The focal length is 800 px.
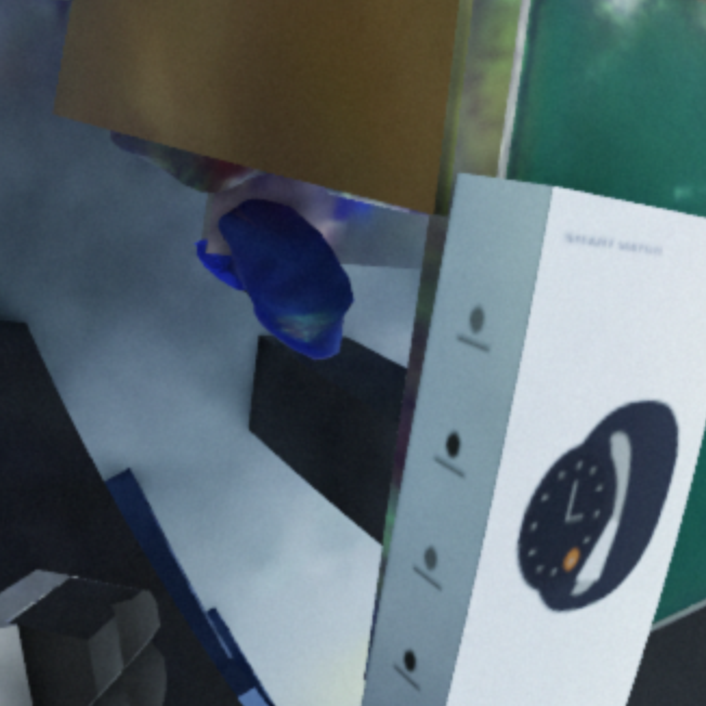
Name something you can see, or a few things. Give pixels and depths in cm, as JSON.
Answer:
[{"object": "white product box", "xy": [512, 531], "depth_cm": 18.2}]

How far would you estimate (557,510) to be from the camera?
189mm

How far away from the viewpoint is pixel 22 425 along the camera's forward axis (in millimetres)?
633

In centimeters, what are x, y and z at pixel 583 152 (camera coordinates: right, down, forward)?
(6.4, -5.5, 20.8)

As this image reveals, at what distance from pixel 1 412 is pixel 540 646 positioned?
567 mm

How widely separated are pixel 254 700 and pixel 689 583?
0.519 meters

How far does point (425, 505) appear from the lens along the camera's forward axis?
0.646ft

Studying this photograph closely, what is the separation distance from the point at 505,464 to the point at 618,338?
0.136ft

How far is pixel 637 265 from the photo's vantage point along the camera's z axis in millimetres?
181

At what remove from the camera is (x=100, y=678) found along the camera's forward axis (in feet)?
0.252

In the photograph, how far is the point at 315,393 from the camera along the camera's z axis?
0.962 metres

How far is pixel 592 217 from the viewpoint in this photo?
169 millimetres

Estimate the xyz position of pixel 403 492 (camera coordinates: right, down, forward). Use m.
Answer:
(0.012, 0.036, 0.205)

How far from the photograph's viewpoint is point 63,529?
487 mm
